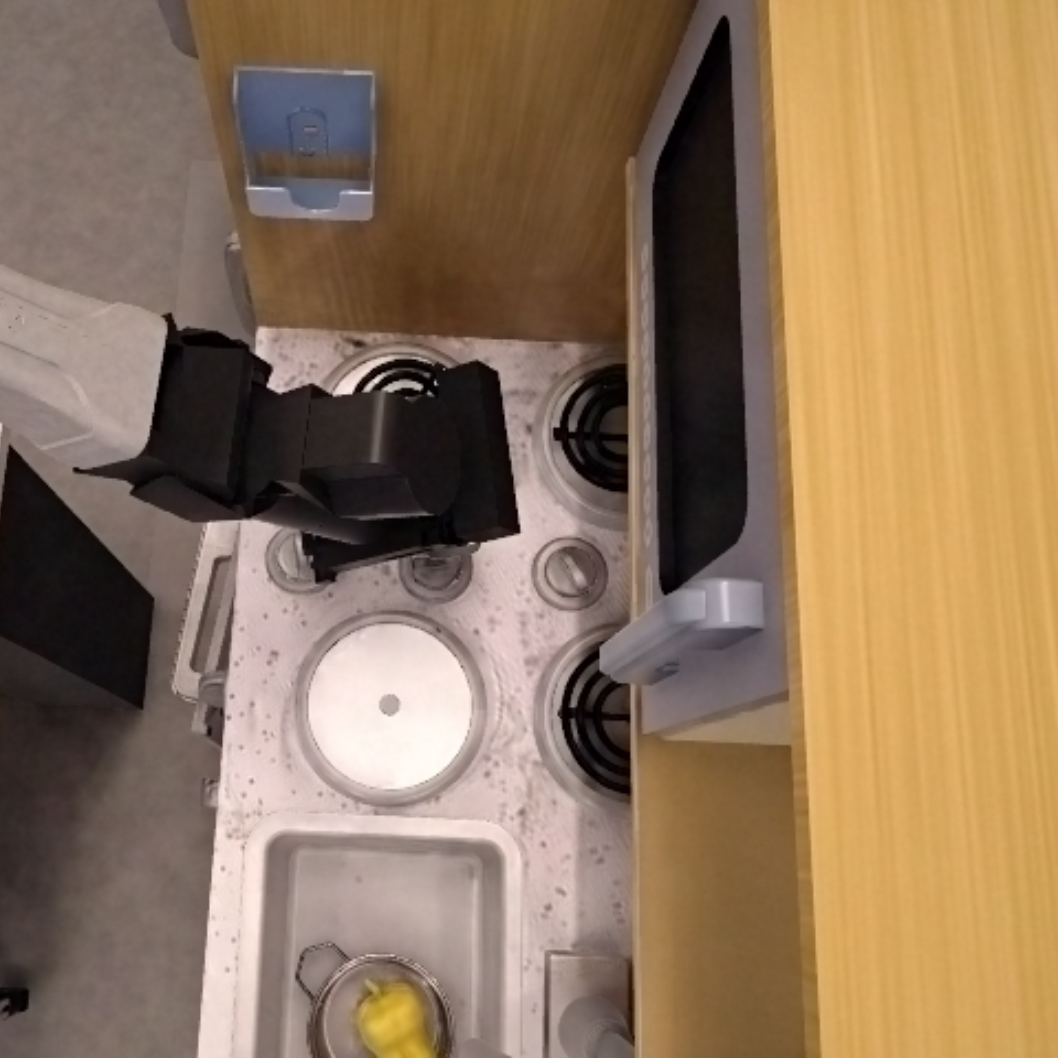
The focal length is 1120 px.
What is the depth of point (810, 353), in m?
0.358
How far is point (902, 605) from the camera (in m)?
0.337
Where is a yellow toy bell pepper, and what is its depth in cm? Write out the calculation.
Pixel: (386, 1019)
Edge pixels: (357, 1018), (422, 1018)
Apparent span = 422 - 357 = 65 px
True span: about 4.4 cm
Distance from the camera = focal length * true span / apparent span = 1120 * 4.4 / 65 = 75.8 cm
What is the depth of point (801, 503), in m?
0.345
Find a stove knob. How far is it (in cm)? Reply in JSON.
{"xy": [569, 580], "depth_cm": 78.7}
